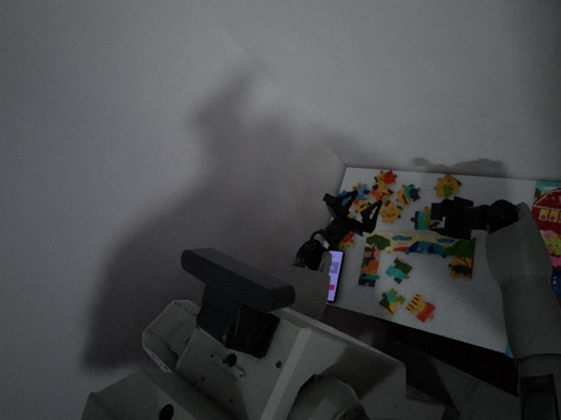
Looking at pixel column 381, row 77 and pixel column 81, row 158, what sits nearer the lens is pixel column 81, row 158.
In the comparison between pixel column 141, row 12 and pixel column 467, row 276, the closer to the camera is pixel column 141, row 12.
Of pixel column 131, row 185 and pixel column 439, row 131, the one sitting further away is pixel column 439, row 131.
